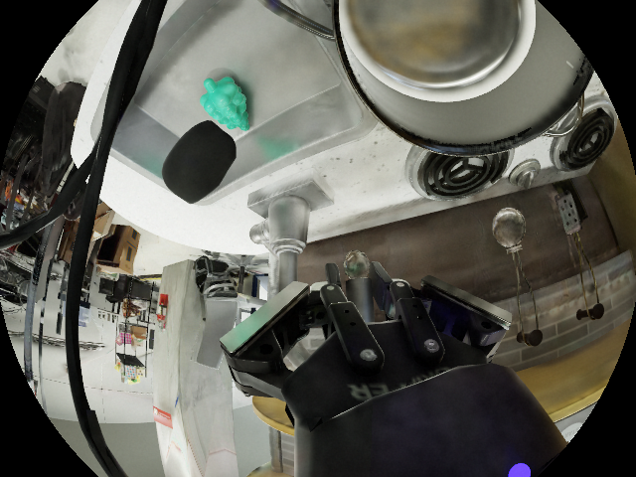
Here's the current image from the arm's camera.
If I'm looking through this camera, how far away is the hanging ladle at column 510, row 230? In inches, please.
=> Depth: 7.3 inches.
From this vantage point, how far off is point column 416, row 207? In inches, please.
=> 11.3 inches, roughly.
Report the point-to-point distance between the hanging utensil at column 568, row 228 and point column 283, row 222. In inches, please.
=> My estimate is 13.2 inches.
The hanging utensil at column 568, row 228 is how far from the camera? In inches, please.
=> Approximately 5.5 inches.
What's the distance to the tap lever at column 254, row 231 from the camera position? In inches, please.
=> Depth: 9.9 inches.
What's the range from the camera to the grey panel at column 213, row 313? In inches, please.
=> It's 65.7 inches away.
